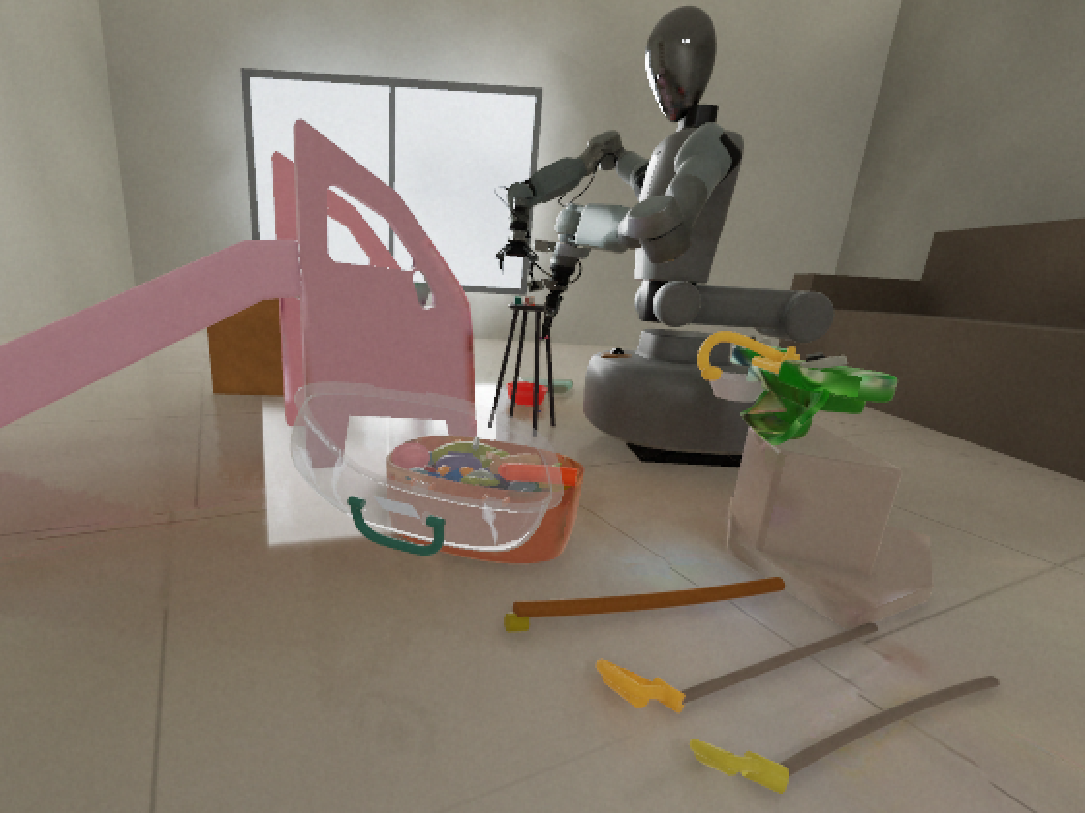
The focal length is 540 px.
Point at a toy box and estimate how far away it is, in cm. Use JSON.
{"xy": [520, 515], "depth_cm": 64.5}
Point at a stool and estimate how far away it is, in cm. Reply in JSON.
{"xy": [524, 324], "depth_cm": 175.7}
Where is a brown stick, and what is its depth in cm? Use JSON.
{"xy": [712, 593], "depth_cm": 84.2}
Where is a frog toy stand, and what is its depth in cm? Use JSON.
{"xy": [870, 573], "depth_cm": 91.1}
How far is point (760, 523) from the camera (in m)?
0.966
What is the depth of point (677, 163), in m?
1.237
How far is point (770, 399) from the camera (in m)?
1.038
